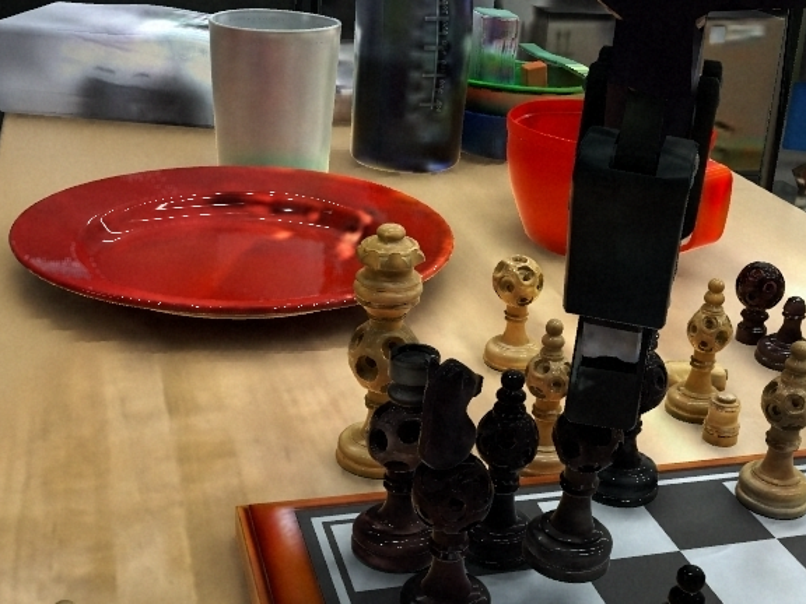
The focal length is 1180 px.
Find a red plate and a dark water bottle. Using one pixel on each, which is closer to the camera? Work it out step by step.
Red plate: pixel (225, 217), depth: about 78.3 cm
Dark water bottle: pixel (414, 115), depth: about 90.2 cm
Compare the depths: 78.3 < 90.2
Answer: red plate
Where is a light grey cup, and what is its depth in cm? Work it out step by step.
Pixel: (286, 56)
Edge pixels: (211, 85), (335, 93)
Span in the image = sqrt((335 - 211)^2 + (93 - 85)^2) = 124 px
Physical span: about 9.0 cm
Distance = focal length * physical span / span in the image = 1180 * 9.0 / 124 = 85.6 cm
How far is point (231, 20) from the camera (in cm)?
88.0
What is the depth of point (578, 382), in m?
0.345
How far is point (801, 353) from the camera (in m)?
0.426
